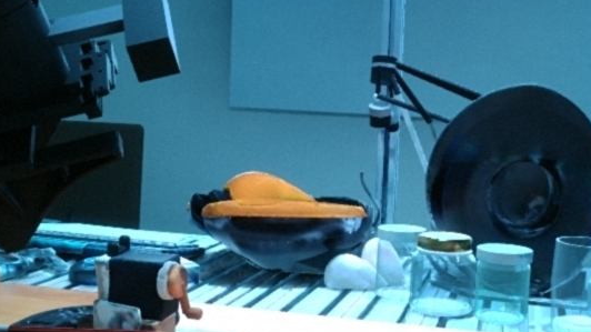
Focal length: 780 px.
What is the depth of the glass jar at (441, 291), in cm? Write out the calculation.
Actual span ≈ 7.4 cm
Endpoints: (440, 316), (444, 252)
Span in pixels = √((444 - 440)² + (316 - 252)²) = 64 px
Distance = focal length · actual span / span in pixels = 780 · 7.4 / 64 = 90.2 cm
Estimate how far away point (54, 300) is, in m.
0.855
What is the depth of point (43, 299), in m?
0.857
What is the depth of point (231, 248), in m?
1.032
